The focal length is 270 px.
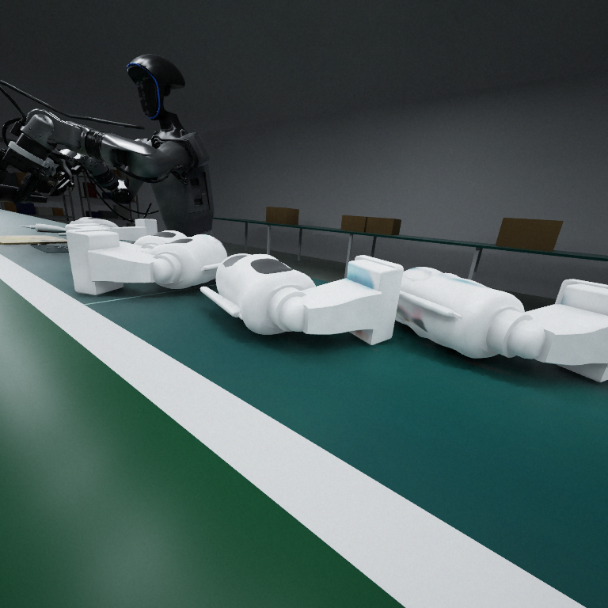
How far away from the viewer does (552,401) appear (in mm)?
217

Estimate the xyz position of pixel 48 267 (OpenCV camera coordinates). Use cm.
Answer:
(-46.7, -6.6, 49.6)

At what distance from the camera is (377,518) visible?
0.391ft

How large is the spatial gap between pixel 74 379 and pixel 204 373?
0.289ft

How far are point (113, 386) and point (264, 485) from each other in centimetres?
13.3

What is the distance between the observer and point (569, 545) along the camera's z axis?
0.377ft

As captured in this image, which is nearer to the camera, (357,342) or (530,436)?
(530,436)

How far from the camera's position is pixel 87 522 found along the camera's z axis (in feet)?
0.356

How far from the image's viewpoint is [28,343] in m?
0.236

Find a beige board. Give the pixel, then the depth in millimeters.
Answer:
[40,240], 767 millimeters

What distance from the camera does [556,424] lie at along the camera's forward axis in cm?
19.0

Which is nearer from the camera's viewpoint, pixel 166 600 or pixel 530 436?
pixel 166 600

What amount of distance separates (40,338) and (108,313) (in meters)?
0.074

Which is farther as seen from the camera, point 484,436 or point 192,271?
point 192,271

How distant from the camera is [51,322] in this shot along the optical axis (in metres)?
0.280

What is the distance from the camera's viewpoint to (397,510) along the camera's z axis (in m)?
0.123

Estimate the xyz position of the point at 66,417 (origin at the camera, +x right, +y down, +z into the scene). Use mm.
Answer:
(-140, 67, 160)

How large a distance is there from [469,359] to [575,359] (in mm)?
77
